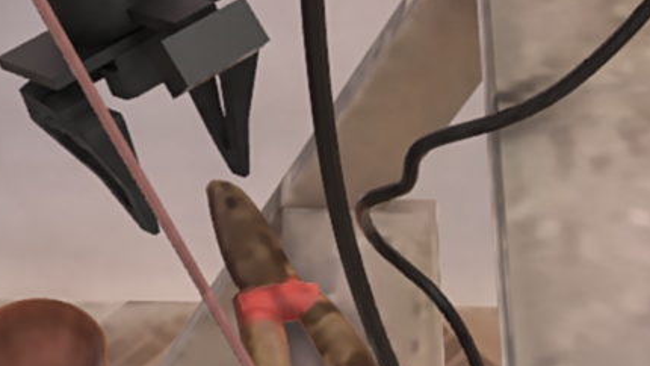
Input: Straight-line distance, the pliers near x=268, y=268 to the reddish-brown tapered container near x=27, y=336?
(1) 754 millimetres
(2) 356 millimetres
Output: 1
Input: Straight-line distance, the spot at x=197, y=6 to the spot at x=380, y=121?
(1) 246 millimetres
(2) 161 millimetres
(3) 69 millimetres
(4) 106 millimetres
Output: 2
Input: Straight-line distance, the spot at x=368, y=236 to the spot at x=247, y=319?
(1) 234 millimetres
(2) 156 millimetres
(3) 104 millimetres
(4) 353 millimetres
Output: 3
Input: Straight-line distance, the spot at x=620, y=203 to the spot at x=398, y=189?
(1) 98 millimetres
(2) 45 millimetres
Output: 1
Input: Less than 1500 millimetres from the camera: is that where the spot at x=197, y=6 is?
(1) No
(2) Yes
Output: 2
